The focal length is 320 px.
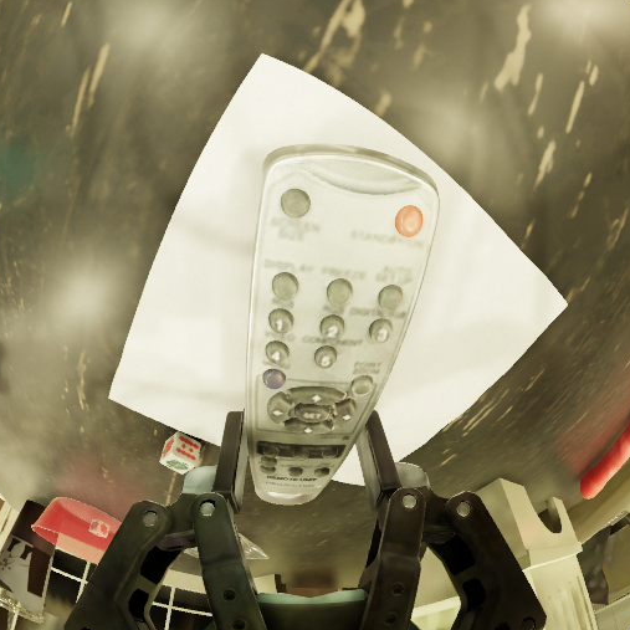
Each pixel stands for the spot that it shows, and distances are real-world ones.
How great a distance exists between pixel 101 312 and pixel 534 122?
0.610 ft

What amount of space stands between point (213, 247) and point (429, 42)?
9.9 centimetres

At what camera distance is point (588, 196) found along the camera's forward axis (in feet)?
0.326

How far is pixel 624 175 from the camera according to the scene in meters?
0.093

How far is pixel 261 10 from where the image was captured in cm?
6.4

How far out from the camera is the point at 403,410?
15.4 centimetres

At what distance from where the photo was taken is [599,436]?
0.225m

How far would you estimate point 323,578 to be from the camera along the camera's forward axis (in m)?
0.389

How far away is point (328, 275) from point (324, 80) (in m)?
0.059

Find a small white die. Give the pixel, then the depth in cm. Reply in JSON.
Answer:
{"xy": [183, 456], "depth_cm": 14.7}

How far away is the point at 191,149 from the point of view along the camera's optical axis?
8.6 centimetres

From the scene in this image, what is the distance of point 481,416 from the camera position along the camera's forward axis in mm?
169

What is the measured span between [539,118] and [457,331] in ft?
0.302

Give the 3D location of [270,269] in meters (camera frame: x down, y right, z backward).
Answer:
(-0.011, -0.011, -0.079)

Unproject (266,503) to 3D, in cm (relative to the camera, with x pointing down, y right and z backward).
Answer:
(14.1, -3.3, -21.1)

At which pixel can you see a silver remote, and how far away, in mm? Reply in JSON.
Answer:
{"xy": [328, 232], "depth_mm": 75}

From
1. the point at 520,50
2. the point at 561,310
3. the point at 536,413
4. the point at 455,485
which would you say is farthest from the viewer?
the point at 455,485

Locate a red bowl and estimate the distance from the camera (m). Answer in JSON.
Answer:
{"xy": [72, 532], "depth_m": 0.187}

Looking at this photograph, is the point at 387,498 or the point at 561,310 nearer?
the point at 387,498

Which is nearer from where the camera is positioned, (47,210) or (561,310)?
(47,210)
